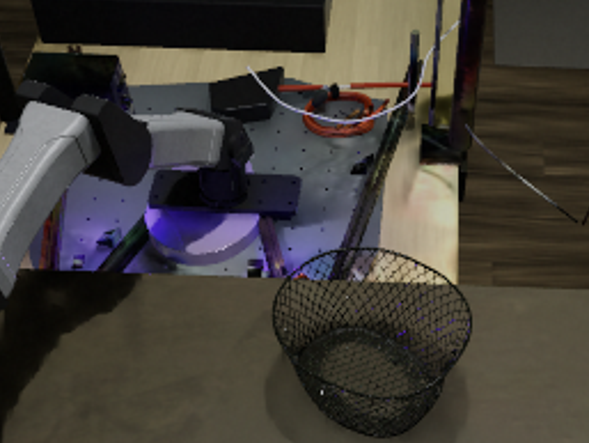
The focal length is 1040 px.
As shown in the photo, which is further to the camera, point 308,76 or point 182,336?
point 308,76

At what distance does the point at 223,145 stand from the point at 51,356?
0.336m

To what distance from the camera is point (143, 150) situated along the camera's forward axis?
3.536ft

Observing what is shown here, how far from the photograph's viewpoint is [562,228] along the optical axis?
2.518 metres

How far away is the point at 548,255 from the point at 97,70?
136.3cm

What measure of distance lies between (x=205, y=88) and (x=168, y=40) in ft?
0.440

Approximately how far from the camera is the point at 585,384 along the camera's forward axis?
106.7 centimetres

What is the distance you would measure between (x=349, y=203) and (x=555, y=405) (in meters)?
0.484

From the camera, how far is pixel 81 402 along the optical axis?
3.557ft

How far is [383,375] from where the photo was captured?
3.575ft

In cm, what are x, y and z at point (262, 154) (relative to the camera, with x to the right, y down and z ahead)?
(-4.5, -9.3, 151.8)

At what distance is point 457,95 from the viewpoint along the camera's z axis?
1.460 meters

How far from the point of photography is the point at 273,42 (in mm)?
1696

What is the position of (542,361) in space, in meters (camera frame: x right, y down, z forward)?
(0.265, 0.149, 1.092)

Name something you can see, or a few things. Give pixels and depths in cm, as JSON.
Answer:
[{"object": "black basket", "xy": [319, 347], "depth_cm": 111.6}]

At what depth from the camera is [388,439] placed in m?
1.031

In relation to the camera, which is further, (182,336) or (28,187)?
(182,336)
